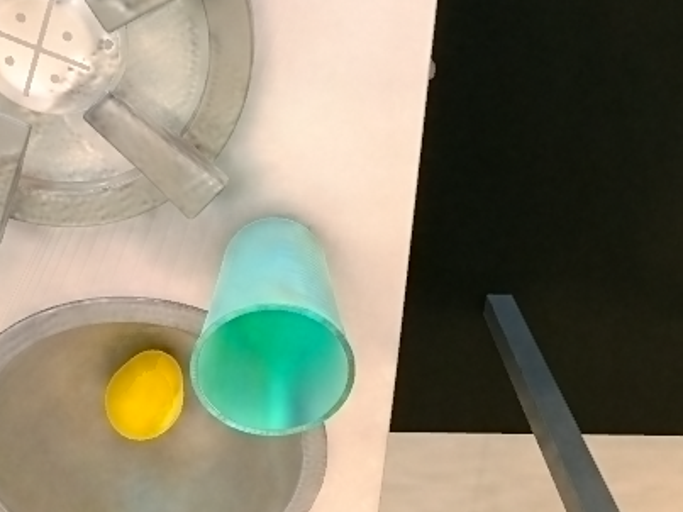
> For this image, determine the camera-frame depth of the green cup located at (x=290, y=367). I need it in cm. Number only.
25.5
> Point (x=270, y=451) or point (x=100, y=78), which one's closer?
point (x=100, y=78)
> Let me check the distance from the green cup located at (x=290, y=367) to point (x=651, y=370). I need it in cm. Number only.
82.7
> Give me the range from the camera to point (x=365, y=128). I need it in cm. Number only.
25.8
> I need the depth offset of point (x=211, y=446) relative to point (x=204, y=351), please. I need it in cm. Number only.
16.0
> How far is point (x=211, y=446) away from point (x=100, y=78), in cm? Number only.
22.0
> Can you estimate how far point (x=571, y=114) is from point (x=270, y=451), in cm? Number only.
56.0
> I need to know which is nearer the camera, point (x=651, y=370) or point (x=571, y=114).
point (x=571, y=114)
